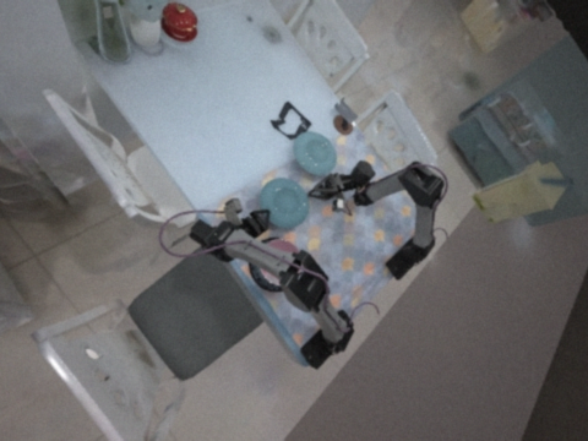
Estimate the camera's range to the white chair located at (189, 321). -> Its depth is about 1.191 m.
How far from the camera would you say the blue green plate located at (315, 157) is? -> 1.145 m.
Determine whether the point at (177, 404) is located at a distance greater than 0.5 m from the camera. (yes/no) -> yes
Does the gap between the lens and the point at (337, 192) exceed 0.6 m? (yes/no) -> yes
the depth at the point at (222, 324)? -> The camera is 1.230 m from the point at (222, 324).
